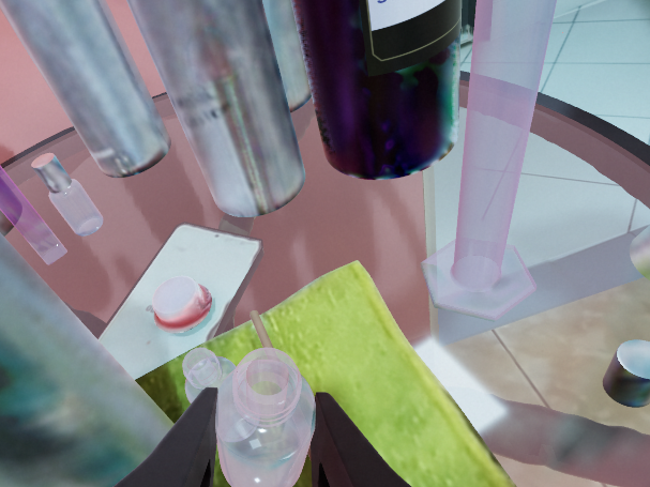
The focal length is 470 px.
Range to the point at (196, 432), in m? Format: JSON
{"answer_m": 0.079}
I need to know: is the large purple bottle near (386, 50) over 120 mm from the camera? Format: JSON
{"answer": true}
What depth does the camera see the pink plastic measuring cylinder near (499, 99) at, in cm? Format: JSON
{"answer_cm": 16.1}
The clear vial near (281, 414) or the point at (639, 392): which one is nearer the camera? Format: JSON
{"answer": "clear vial near (281, 414)"}
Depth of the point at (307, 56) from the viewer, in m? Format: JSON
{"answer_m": 0.278}
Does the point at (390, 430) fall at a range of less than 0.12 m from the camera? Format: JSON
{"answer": false}
